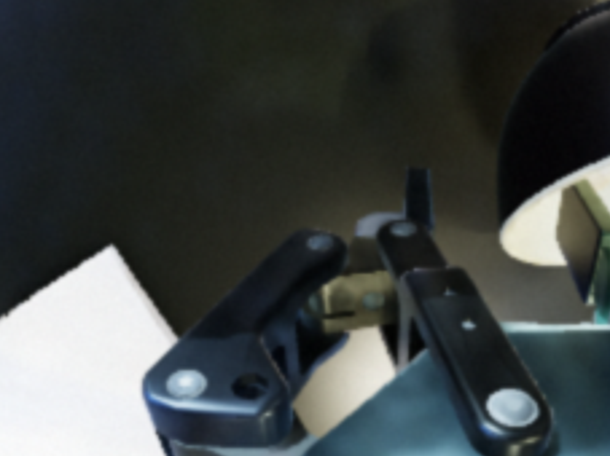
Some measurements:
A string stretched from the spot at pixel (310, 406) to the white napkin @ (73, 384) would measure 11.4 centimeters.
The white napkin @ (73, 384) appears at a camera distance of 25.3 centimeters.
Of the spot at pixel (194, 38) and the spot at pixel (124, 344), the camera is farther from the spot at pixel (124, 344).
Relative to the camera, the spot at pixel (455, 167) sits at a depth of 21.3 centimeters.
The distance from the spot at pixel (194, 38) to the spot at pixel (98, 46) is 4.0 centimeters.
